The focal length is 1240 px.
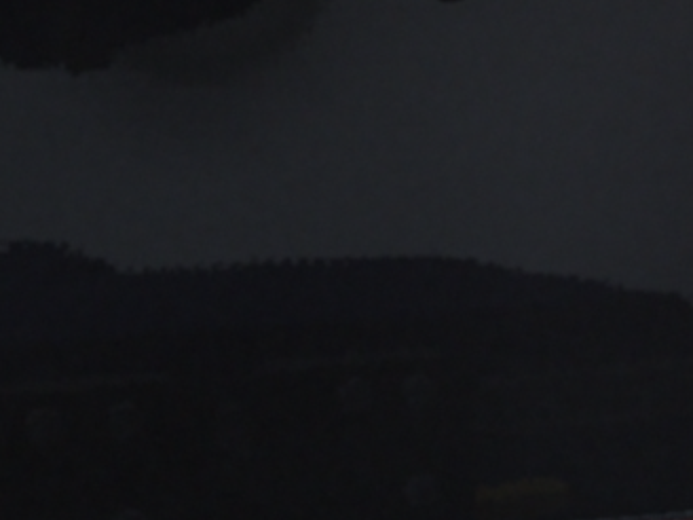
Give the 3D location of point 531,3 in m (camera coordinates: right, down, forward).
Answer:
(0.013, -0.018, 0.085)

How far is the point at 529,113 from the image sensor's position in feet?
0.283

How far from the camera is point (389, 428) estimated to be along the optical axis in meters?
0.088

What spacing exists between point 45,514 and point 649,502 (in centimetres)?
4.3

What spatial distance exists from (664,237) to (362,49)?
0.026m

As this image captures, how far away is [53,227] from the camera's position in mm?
82

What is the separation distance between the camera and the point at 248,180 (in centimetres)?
8.4

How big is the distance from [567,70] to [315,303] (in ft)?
0.078

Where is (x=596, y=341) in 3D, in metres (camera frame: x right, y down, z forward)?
(0.018, 0.006, 0.089)

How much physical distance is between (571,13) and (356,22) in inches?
0.59

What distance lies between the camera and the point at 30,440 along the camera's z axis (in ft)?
0.275

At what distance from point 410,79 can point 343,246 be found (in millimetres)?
12

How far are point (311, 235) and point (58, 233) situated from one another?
0.054 feet

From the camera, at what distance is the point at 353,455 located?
0.087 m

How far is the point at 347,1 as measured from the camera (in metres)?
0.084

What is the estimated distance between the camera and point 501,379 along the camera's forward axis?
0.290 feet

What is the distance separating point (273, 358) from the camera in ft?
0.281

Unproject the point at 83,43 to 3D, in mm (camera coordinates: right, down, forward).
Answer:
(-17, -14, 81)
